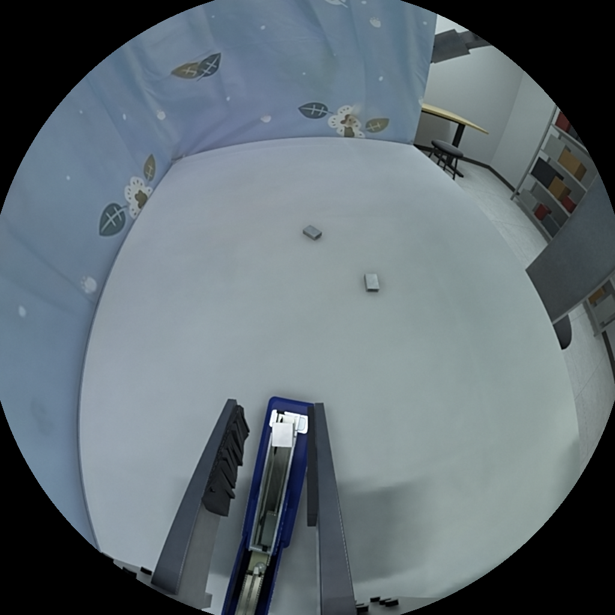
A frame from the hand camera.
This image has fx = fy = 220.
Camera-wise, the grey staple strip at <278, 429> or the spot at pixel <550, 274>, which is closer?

the grey staple strip at <278, 429>

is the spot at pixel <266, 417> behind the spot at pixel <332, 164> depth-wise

nope

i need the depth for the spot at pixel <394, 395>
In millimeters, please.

156 mm

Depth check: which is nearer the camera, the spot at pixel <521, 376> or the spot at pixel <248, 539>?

the spot at pixel <248, 539>

